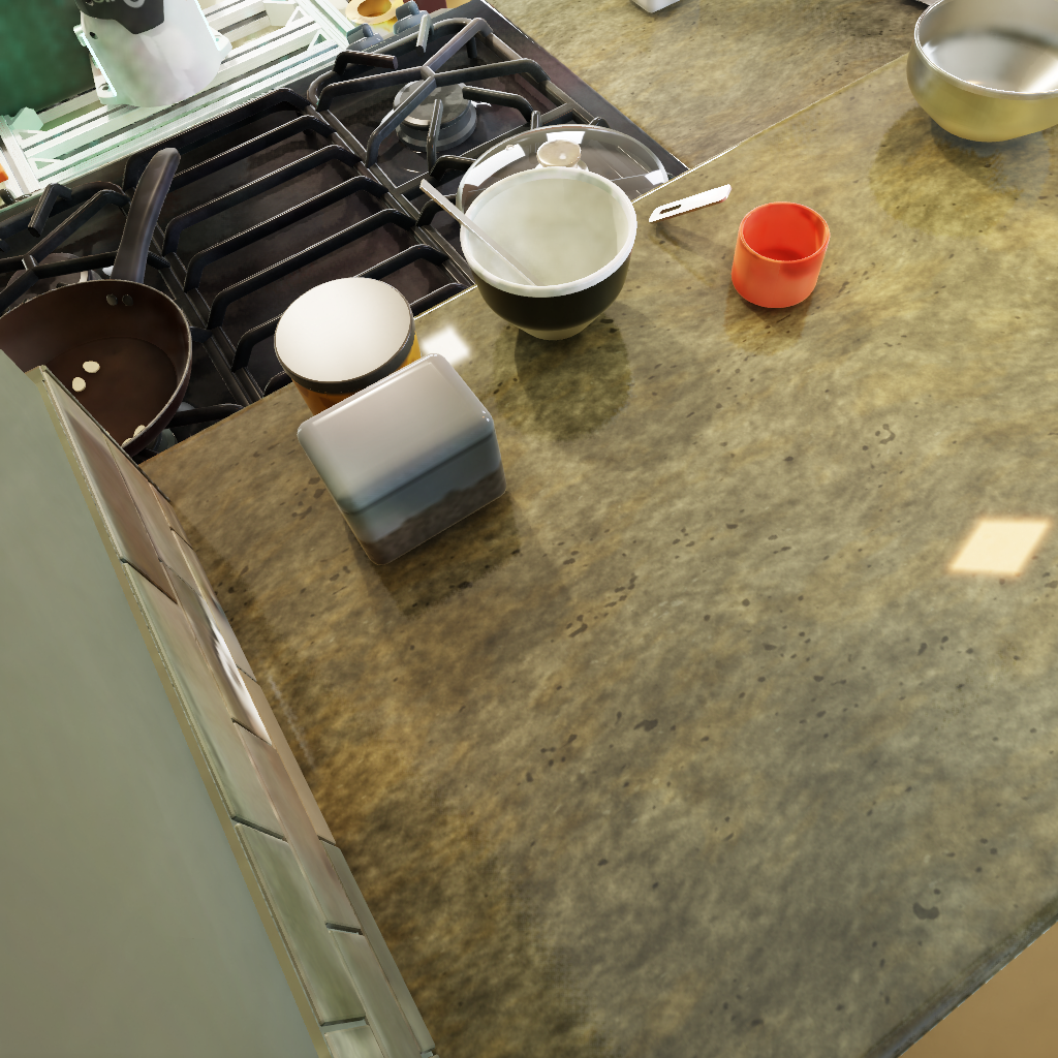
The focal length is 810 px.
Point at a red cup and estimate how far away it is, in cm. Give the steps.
Pixel: (791, 262)
Edge pixels: (770, 307), (789, 202)
Apparent size = sqrt((789 - 770)**2 + (307 - 202)**2) = 107 px
Actual size ~ 6.6 cm
Depth = focal length * actual size / apparent size = 810 * 6.6 / 107 = 50.0 cm
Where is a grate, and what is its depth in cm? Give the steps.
Pixel: (254, 282)
Edge pixels: (184, 291), (374, 176)
Apparent size = sqrt((374 - 184)**2 + (291 - 176)**2) = 222 px
Actual size ~ 21.3 cm
Depth = focal length * actual size / apparent size = 810 * 21.3 / 222 = 77.7 cm
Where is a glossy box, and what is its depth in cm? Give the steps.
Pixel: (438, 455)
Edge pixels: (332, 500), (486, 409)
Apparent size = sqrt((486 - 332)**2 + (500 - 409)**2) = 179 px
Actual size ~ 8.9 cm
Depth = focal length * actual size / apparent size = 810 * 8.9 / 179 = 40.3 cm
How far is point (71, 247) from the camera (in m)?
0.88
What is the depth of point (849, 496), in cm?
45.6
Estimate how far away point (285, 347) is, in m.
0.46
